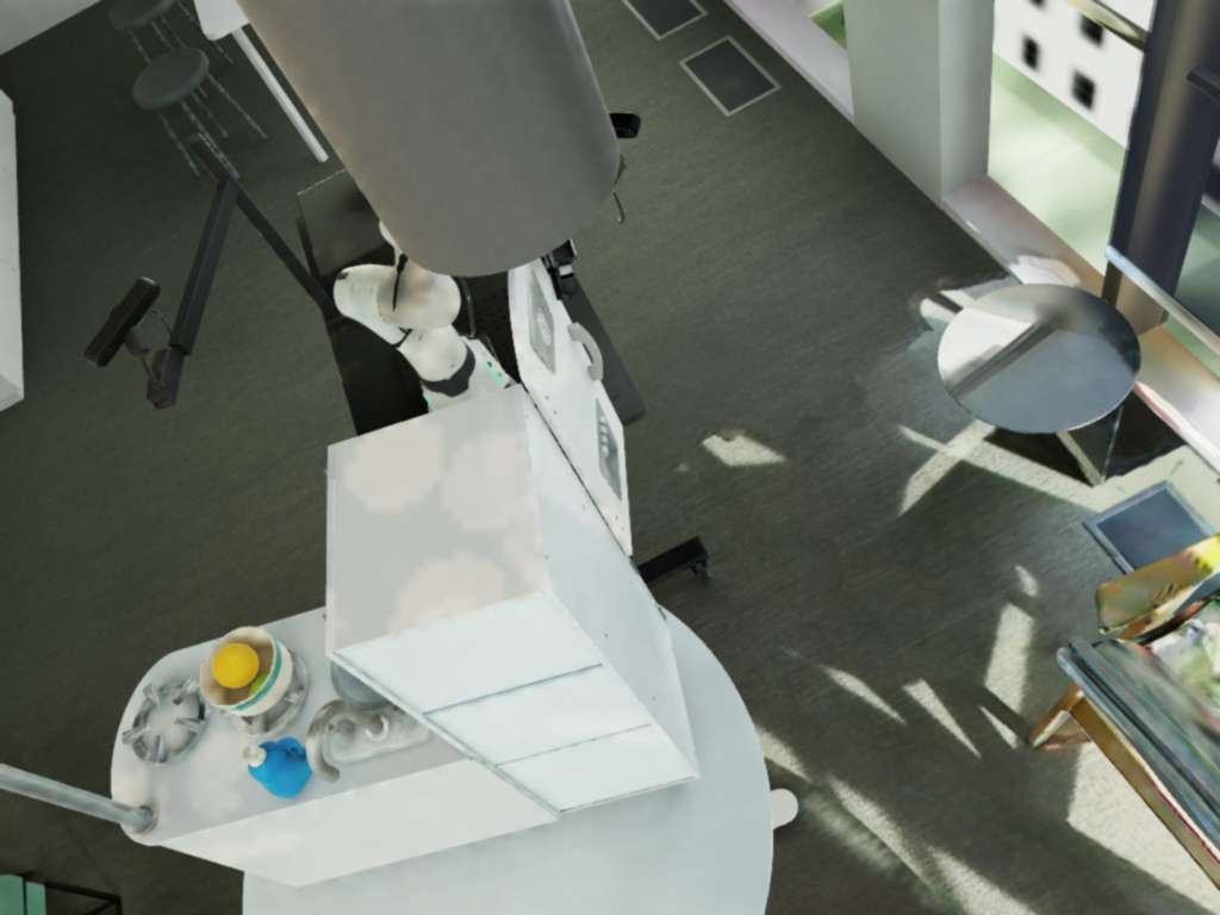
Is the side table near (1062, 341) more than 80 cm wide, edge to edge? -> No.
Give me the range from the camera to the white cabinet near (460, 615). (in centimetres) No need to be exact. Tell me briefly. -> Roughly 101 cm from the viewpoint.
